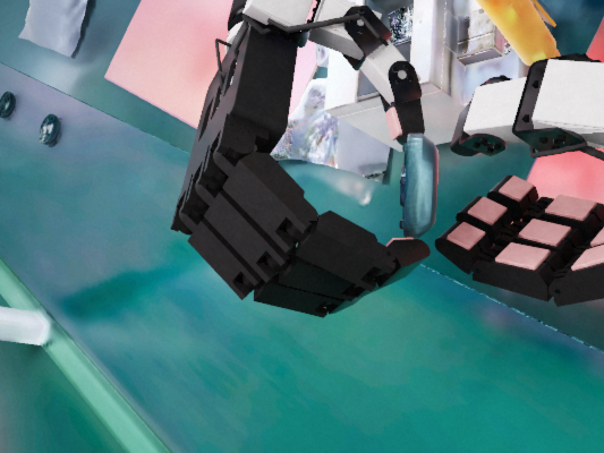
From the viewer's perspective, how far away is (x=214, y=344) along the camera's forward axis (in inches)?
38.32

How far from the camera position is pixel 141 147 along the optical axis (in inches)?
48.86

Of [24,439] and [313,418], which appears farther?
[24,439]

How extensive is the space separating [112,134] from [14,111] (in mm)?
521

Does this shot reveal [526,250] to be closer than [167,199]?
Yes

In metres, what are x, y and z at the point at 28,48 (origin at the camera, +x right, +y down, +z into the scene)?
(-0.698, -0.456, 1.730)

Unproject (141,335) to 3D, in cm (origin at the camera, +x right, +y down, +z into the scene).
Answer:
(-26.1, 17.7, 110.0)

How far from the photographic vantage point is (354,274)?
42.9cm

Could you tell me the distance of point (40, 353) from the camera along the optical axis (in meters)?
1.31

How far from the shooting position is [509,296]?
0.69 m

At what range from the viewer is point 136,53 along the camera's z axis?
1.32 meters

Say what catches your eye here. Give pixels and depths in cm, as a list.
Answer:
- dark round disc (52,126): 147.4 cm

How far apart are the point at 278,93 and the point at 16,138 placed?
1.38m

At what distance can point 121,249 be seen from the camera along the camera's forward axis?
1.20m

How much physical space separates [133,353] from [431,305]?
560 millimetres

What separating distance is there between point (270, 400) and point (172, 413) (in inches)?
7.92

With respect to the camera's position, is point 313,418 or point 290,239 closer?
point 290,239

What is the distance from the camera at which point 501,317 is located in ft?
2.26
